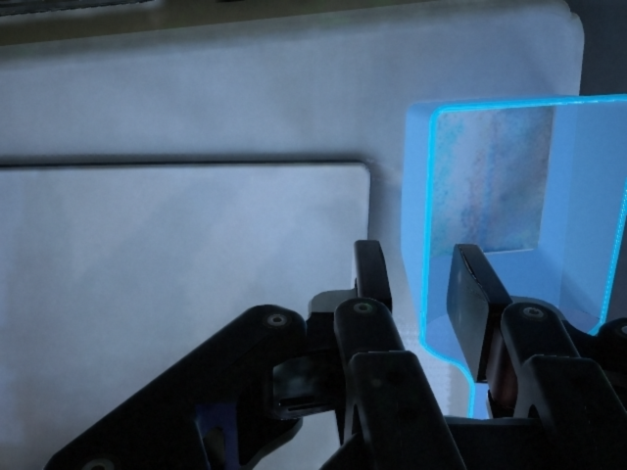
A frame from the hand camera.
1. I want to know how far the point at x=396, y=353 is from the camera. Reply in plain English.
From the lens, the point at x=396, y=353 is about 105 mm away.
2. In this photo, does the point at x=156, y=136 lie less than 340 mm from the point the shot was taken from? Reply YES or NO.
YES
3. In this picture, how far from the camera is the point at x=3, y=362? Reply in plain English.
Measured from the camera, the point at x=3, y=362 is 214 mm away.
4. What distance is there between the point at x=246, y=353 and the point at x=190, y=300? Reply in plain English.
The real-world distance between the point at x=246, y=353 and the point at x=190, y=300 is approximately 104 mm.
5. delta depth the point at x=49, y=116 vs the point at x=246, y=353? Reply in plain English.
How much farther the point at x=49, y=116 is than the point at x=246, y=353 from the camera: 73 mm.
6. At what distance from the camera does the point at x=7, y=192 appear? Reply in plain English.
From the viewpoint of this photo, the point at x=7, y=192 is 189 mm away.
